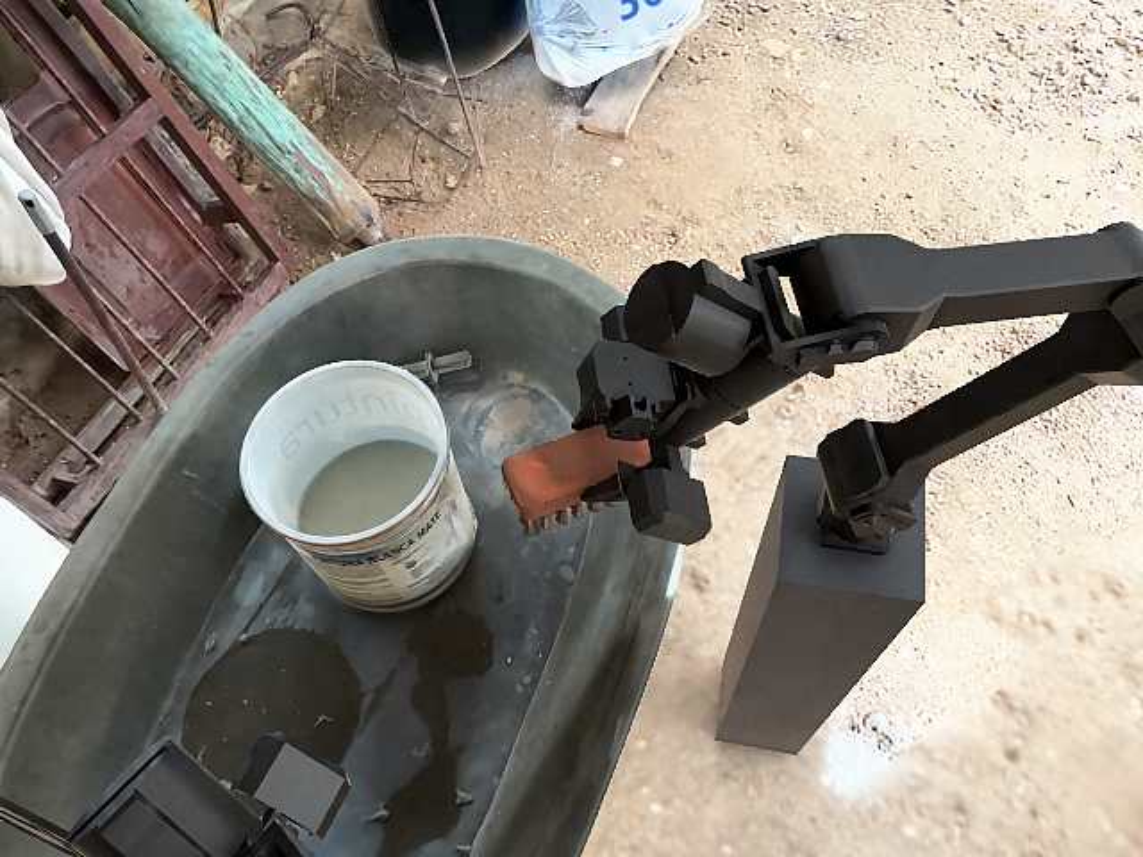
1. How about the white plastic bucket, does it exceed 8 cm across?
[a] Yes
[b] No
[a] Yes
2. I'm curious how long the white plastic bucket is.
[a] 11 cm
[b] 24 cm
[b] 24 cm
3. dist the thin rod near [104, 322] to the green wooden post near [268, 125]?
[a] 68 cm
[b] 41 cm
[a] 68 cm
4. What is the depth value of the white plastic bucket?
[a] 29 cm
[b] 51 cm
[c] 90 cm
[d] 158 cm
[c] 90 cm
